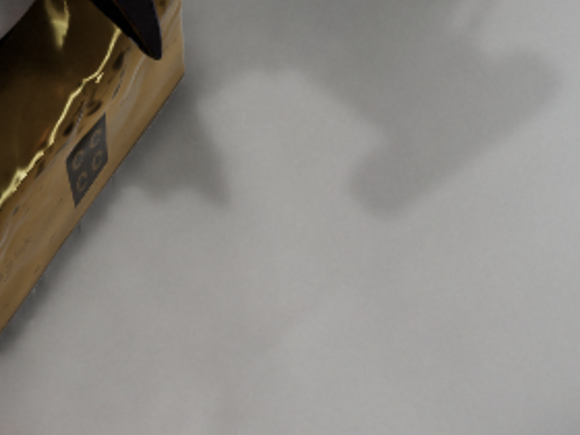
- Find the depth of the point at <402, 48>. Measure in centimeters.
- Maybe 65.4 cm.
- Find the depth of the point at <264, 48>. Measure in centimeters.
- Depth: 65.4 cm.
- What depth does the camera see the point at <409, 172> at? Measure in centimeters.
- It's 62.9 cm away.
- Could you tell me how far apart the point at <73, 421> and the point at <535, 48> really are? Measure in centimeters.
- That's roughly 21.4 cm.
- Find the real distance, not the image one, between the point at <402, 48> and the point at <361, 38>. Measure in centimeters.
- About 1.6 cm.
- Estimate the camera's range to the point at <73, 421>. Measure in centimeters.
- It's 58.3 cm away.
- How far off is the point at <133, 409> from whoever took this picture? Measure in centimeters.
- Around 58.5 cm.
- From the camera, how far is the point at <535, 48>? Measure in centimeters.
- Estimated at 65.5 cm.
